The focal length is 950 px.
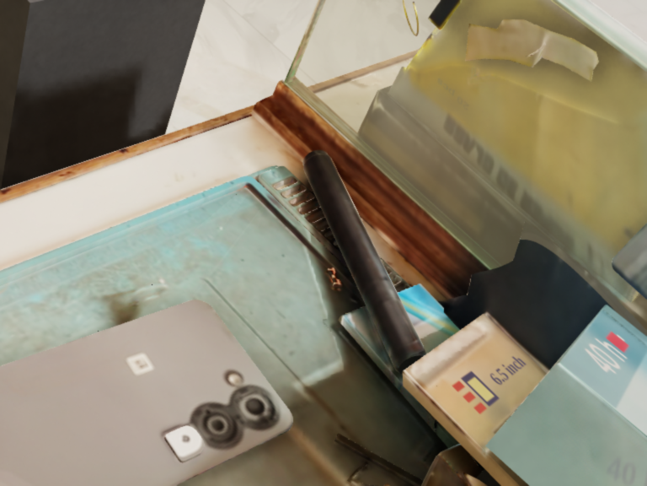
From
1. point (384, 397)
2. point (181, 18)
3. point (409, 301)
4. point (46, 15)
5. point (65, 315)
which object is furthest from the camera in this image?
point (181, 18)

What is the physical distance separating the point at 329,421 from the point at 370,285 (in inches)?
2.68

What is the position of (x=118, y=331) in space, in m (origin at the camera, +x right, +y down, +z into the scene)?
(-0.083, 0.036, 0.385)

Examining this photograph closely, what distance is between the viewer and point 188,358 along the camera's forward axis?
1.271ft

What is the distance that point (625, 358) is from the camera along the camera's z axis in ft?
1.232

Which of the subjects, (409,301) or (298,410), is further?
(409,301)

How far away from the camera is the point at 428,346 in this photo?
433mm

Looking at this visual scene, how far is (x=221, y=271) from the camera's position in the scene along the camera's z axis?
43.3cm

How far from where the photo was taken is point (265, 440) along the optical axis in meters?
0.373

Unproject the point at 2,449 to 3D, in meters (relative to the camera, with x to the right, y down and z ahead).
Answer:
(-0.112, 0.072, 0.332)

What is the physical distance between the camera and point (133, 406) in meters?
0.363

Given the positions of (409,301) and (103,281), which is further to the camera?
(409,301)

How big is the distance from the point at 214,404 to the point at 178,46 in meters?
0.344

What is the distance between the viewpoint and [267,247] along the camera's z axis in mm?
454

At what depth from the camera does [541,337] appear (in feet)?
1.450

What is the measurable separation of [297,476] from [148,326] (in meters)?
0.086

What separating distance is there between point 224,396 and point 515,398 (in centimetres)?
12.5

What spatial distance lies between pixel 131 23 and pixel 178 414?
0.316 metres

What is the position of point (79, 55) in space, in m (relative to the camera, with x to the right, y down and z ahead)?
(-0.150, -0.116, 0.585)

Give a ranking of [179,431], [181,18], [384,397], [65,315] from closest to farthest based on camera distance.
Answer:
[179,431] → [65,315] → [384,397] → [181,18]

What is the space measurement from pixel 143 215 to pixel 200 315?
61 millimetres

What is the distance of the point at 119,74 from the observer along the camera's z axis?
2.054 ft

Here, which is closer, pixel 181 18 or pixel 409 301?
pixel 409 301
